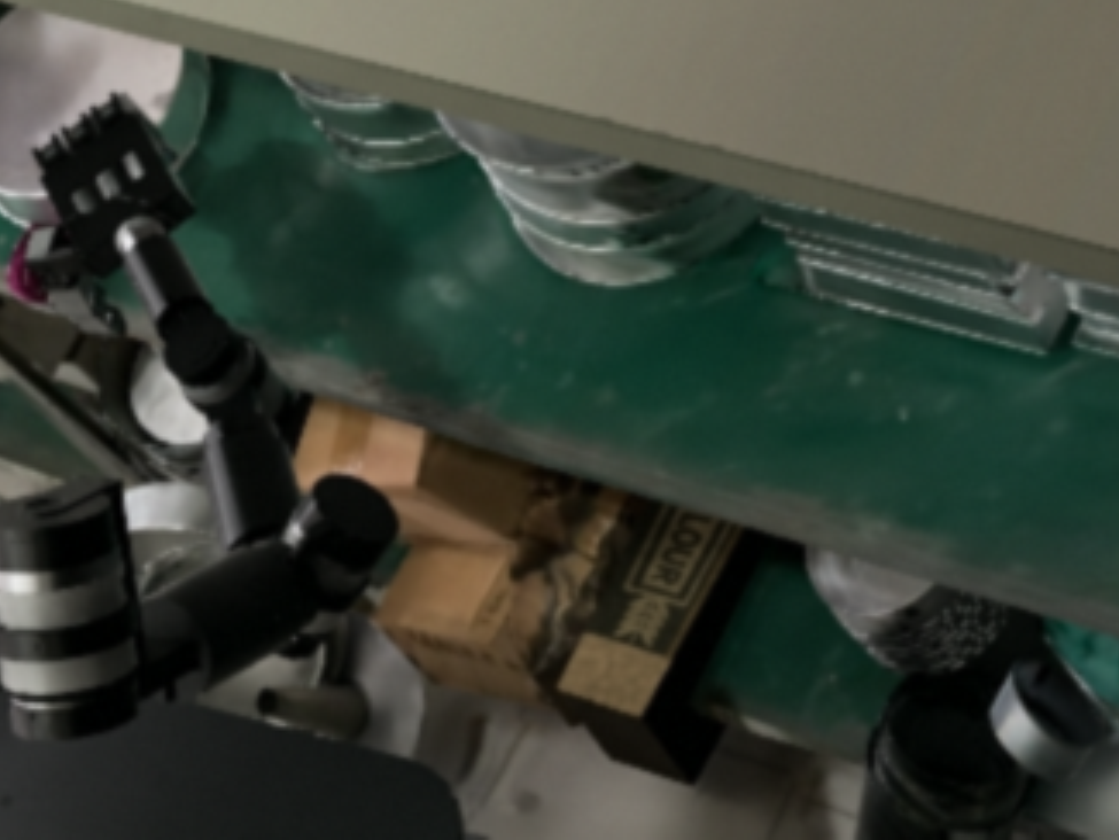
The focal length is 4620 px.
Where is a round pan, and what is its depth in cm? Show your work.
Location: (600, 191)
Edge pixels: (502, 190), (701, 194)
Apparent span = sqrt((701 - 502)**2 + (194 - 190)**2) = 199 px
Actual span ~ 17.1 cm
Distance from the camera = focal length * actual span / apparent span = 4620 * 17.1 / 199 = 397.0 cm
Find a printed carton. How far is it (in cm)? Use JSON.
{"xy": [683, 741], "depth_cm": 438.9}
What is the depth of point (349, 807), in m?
4.146
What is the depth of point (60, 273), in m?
3.879
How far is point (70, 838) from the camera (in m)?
4.254
